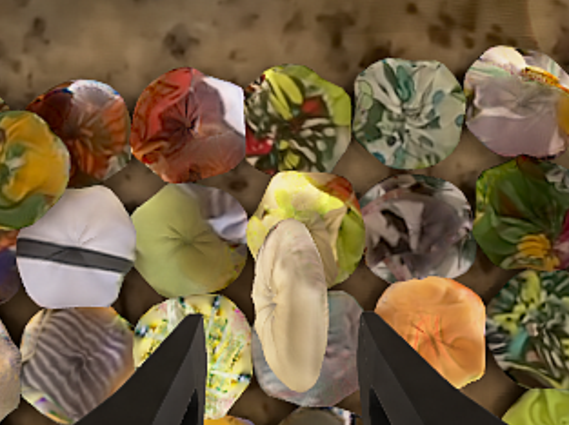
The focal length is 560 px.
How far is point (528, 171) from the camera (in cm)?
17.1
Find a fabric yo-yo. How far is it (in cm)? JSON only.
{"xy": [295, 276], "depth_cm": 14.1}
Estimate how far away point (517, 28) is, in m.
0.184
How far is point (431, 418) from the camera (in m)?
0.071
